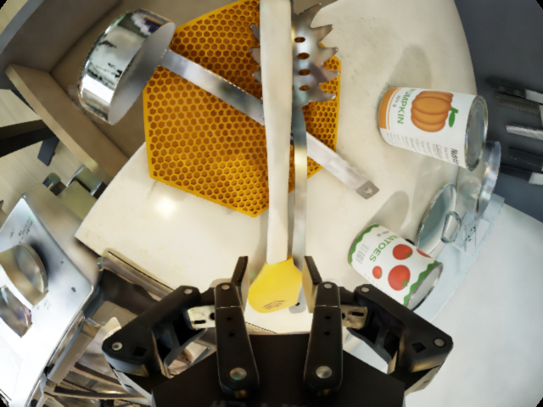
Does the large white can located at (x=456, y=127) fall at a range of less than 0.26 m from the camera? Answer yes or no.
yes
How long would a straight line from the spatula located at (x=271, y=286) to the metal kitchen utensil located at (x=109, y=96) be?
0.208 m
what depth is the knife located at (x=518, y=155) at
0.313 m
